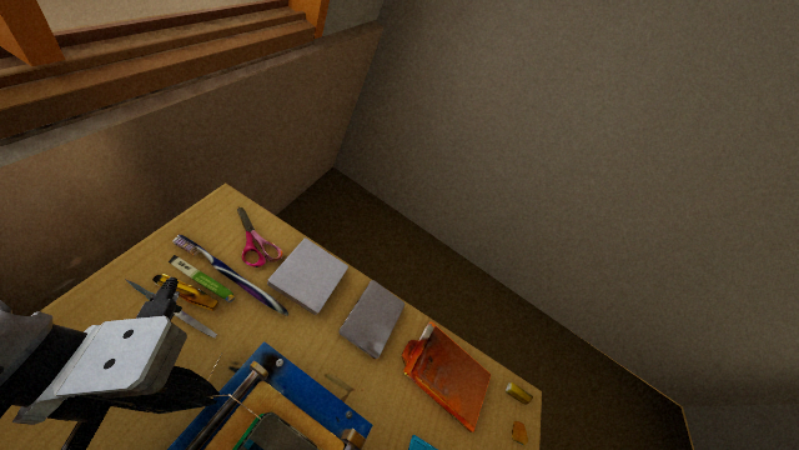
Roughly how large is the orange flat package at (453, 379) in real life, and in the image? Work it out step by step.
True span ≈ 15.9 cm
Edge pixels: (410, 340), (481, 404)
Apparent span = √((481 - 410)² + (404 - 340)²) = 96 px
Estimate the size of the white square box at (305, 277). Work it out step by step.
True span ≈ 9.8 cm
Edge pixels: (291, 299), (324, 250)
Apparent span = √((324 - 291)² + (299 - 250)²) = 59 px
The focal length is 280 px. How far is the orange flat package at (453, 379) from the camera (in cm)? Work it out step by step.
Distance = focal length × true span / apparent span = 280 × 15.9 / 96 = 46.4 cm
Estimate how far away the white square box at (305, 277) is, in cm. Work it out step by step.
Distance = focal length × true span / apparent span = 280 × 9.8 / 59 = 46.5 cm
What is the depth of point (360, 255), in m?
1.426
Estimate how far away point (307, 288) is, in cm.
45.0
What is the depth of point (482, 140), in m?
1.215
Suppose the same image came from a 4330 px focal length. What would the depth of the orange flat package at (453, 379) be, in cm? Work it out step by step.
Distance = focal length × true span / apparent span = 4330 × 15.9 / 96 = 717.2 cm
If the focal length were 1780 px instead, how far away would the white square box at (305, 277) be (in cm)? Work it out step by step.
Distance = focal length × true span / apparent span = 1780 × 9.8 / 59 = 295.7 cm
